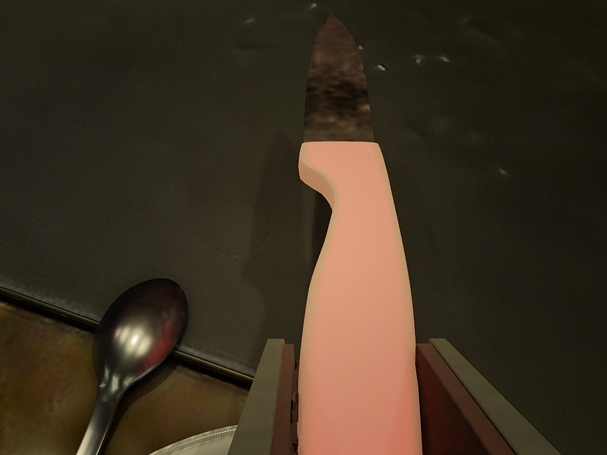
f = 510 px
**How much further away from here is the silver spoon at pixel [150, 334] than the knife at pixel [349, 168]?**
2.9 centimeters

**How much further away from here is pixel [565, 249] than pixel [125, 320]?**
3.8 centimeters

**How much further away from here is pixel [534, 15] than pixel [379, 124]?**
9.1 centimeters

**How much further away from here is pixel [536, 84] than pixel [533, 440]?**
23.4 centimeters

